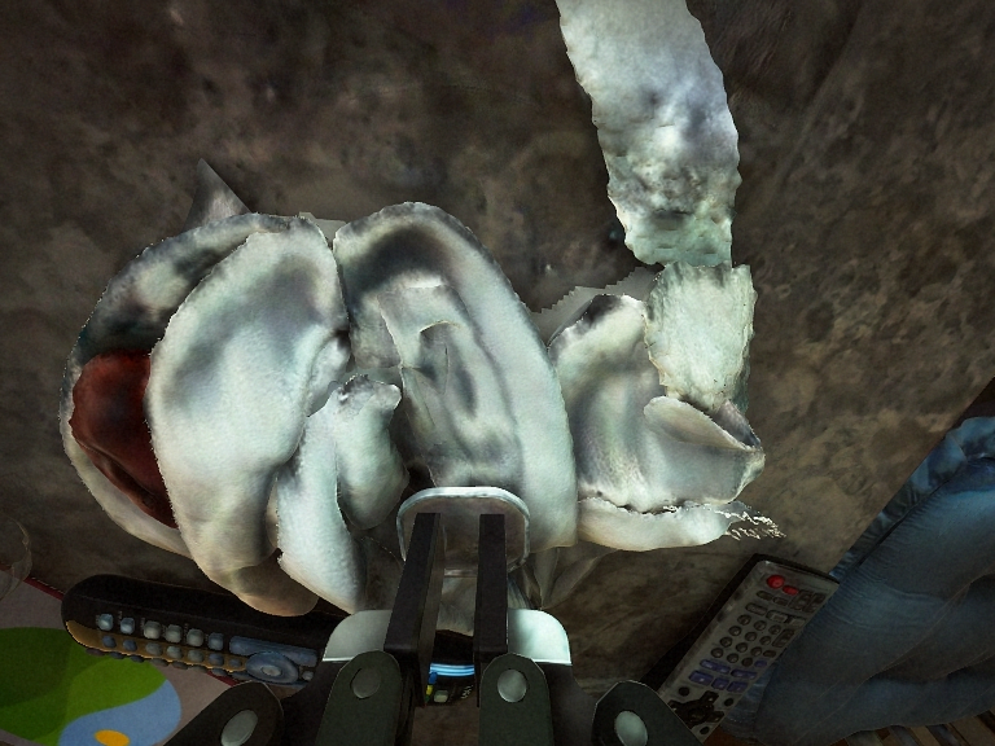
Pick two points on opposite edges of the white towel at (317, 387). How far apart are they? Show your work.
True size ≈ 23.3 cm
Endpoints: (77, 474), (731, 240)
Size in the image = sqrt((731 - 77)^2 + (474 - 240)^2) = 695 px
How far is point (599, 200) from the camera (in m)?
0.149
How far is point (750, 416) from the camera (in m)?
0.189
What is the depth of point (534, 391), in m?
0.126
